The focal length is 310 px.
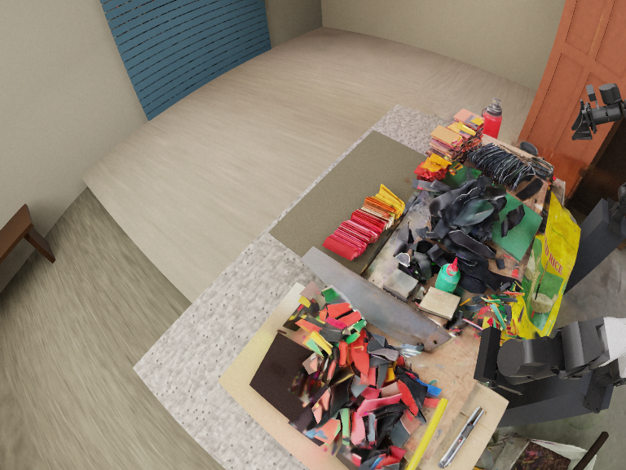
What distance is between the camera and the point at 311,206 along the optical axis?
0.961 metres

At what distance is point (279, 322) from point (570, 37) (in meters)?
2.106

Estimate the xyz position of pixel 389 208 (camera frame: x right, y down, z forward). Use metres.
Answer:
(0.224, -0.078, 0.888)

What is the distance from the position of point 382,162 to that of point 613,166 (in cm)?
178.0

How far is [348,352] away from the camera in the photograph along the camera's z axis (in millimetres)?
628

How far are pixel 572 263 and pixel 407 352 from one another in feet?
2.406

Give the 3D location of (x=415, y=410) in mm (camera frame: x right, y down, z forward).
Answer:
(214, 365, 550)

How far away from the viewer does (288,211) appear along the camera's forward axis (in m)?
0.954

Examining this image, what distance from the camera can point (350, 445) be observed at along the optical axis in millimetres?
529

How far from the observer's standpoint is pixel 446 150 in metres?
0.933

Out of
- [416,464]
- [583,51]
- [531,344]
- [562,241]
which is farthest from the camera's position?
[583,51]

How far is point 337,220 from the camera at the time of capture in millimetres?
922

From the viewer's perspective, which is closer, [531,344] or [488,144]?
[531,344]

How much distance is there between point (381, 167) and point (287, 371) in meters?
0.735

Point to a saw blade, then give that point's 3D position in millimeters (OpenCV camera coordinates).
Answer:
(354, 287), at (101, 129, 746)

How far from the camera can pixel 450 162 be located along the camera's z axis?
92.1cm

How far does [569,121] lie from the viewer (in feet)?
4.474

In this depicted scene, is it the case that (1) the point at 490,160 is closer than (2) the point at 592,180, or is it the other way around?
(1) the point at 490,160

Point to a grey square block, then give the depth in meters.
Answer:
[403, 281], 0.726 meters
